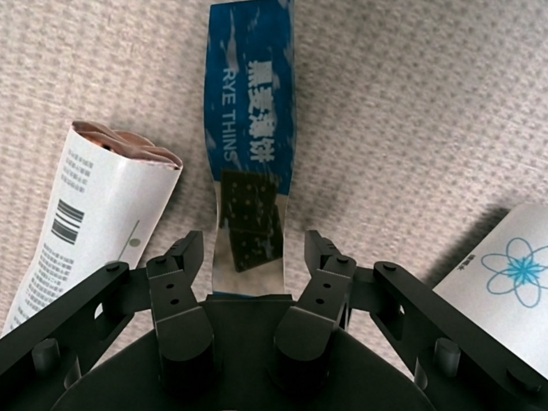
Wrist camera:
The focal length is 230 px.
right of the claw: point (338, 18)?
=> Yes.
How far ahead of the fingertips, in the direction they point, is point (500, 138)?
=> 2.6 cm.
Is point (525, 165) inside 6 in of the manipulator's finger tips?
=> No.
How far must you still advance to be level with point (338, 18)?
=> 2.5 cm.
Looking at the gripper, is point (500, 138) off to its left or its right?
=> Right.
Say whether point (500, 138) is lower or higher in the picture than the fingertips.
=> Higher.
